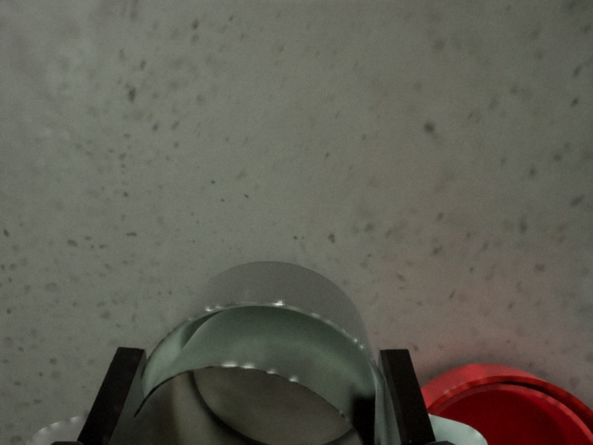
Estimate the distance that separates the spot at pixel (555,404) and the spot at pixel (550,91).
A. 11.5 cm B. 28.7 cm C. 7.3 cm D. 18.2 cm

A.

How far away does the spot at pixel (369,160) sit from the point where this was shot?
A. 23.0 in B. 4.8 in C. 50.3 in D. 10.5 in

D.

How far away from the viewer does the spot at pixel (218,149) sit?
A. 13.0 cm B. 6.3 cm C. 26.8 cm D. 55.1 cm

C.

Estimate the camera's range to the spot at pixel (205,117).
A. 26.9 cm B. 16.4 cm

A.

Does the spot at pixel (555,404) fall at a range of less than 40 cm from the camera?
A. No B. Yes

B.

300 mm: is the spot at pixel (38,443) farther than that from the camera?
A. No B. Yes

A.

